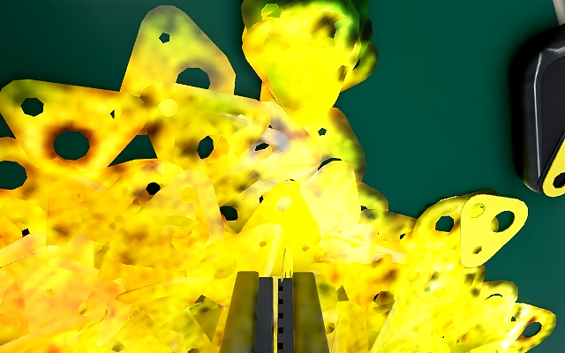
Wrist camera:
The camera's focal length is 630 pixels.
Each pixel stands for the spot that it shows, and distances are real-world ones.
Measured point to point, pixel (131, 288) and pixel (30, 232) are 27 millimetres apart.
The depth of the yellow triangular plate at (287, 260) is 138 millimetres.
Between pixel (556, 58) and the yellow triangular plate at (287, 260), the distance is 80 millimetres.
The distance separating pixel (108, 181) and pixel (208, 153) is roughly 24 millimetres.
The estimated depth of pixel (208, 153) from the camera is 148 millimetres.
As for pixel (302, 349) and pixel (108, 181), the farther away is pixel (108, 181).
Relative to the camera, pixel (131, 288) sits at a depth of 155 millimetres.
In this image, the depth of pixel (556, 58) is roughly 151 millimetres.
